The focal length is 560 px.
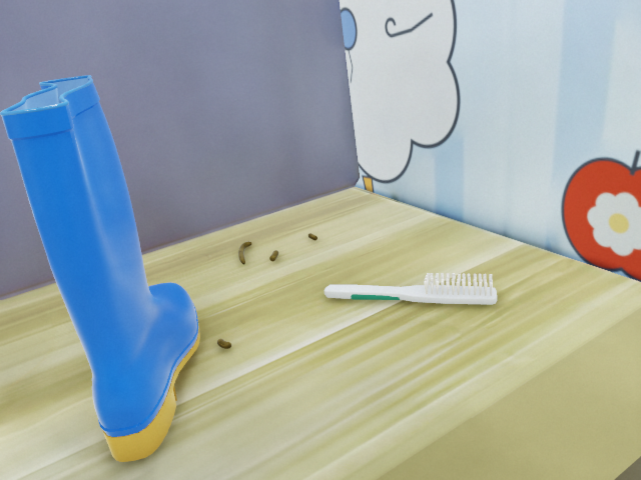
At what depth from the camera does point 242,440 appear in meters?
0.429

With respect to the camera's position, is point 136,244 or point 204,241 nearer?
point 136,244

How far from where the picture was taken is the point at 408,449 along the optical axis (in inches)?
15.82

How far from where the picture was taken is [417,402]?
44.7cm

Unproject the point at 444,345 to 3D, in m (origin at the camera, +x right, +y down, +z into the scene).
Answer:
(0.114, 0.098, 0.514)

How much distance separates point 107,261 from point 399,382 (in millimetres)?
256

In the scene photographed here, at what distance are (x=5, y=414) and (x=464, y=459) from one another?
39.3 centimetres

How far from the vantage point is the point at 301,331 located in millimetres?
564

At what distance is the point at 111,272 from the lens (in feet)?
1.218

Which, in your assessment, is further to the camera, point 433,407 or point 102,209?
point 433,407

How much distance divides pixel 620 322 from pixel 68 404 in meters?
0.509

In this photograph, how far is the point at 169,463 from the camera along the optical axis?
0.415m

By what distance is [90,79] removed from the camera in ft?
1.339

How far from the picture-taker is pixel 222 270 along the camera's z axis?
72.1 cm

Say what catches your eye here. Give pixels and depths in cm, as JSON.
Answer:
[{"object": "blue rubber boot", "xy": [95, 251], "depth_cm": 34.8}, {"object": "white scrub brush", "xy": [432, 293], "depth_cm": 58.3}]

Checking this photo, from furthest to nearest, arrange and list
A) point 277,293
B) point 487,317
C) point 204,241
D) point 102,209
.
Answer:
1. point 204,241
2. point 277,293
3. point 487,317
4. point 102,209

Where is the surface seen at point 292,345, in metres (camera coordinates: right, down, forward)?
(-0.027, 0.103, 0.542)

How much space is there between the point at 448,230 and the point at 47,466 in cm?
54.1
